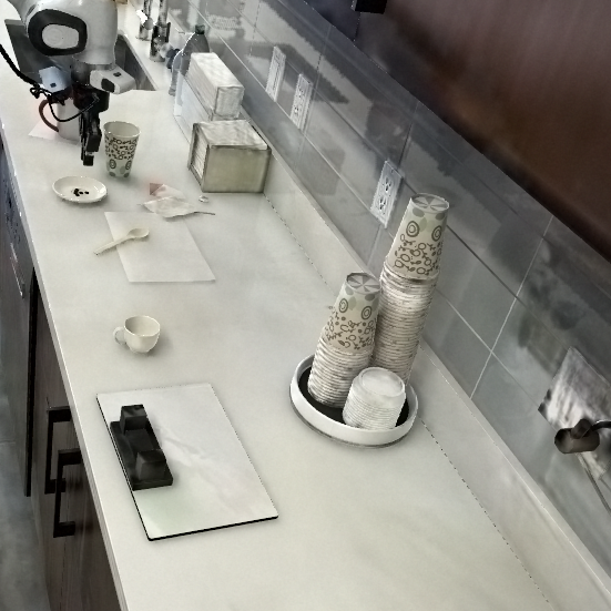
- Which is nearer to us in this shot, the patterned paper cup at 128,133 or the round white tray at 323,416?
- That would be the round white tray.
- How far is the round white tray at 323,416 from the spot at 313,372? Round it.
- roughly 9 centimeters
- I want to know how far the white board at 191,507 is from the camera. Round it.
- Close to 117 centimeters.
- Which is at a greater distance from the camera, the spot at 464,529 or the spot at 562,433?
- The spot at 464,529, it's more distant.
- What's the camera depth reading for the spot at 454,167? Round it.
- I'd estimate 140 centimeters.
- The spot at 313,372 is how far from the camera? Round it.
- The depth is 141 centimeters.
- Along the viewing direction, how far away is the spot at 499,319? Round it.
- Roughly 130 centimeters from the viewpoint.
- What distance is the spot at 450,404 from the camera at? Round it.
- That's 139 centimeters.
